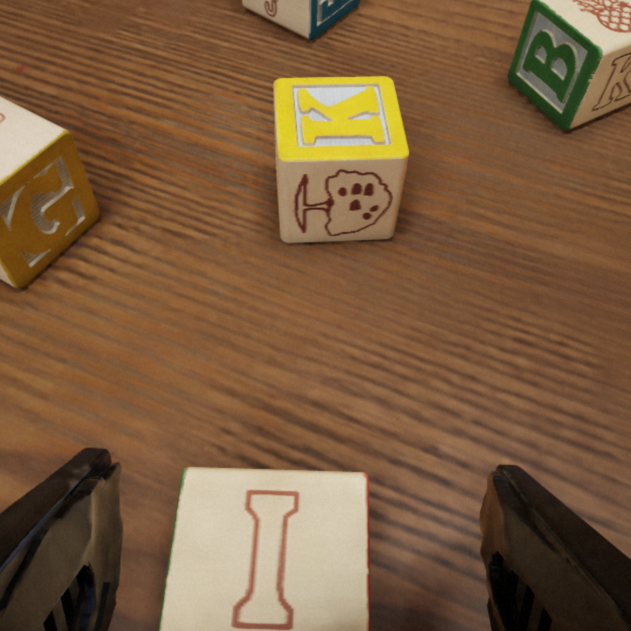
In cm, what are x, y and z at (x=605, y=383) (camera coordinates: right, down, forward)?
(6.9, 1.6, 15.3)

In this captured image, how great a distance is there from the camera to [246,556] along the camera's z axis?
102 millimetres

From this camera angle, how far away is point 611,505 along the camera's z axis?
0.138 meters

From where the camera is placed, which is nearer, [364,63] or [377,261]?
[377,261]

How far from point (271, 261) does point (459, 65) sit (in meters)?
0.103

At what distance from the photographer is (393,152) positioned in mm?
150

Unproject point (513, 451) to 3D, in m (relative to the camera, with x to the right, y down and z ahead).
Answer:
(0.044, 0.030, 0.144)

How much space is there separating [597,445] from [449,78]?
128 millimetres

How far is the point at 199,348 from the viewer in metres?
0.156

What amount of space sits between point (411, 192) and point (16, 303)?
107mm

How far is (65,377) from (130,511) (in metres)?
0.036

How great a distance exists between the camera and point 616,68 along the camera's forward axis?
0.185 m

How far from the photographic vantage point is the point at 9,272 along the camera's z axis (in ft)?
0.513

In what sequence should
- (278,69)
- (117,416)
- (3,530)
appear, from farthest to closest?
(278,69) → (117,416) → (3,530)

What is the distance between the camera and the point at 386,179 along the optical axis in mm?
155

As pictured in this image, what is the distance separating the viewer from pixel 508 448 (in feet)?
0.473

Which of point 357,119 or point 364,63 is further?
point 364,63
